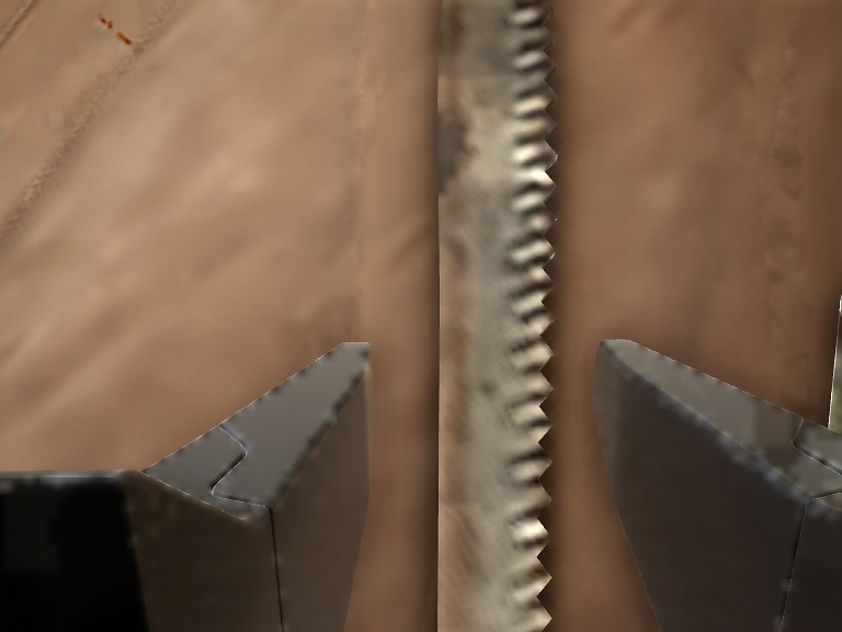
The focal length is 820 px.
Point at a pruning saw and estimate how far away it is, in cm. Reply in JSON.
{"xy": [482, 61], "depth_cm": 13.8}
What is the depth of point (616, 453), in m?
0.101
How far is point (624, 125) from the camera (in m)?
0.142
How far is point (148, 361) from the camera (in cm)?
14.0
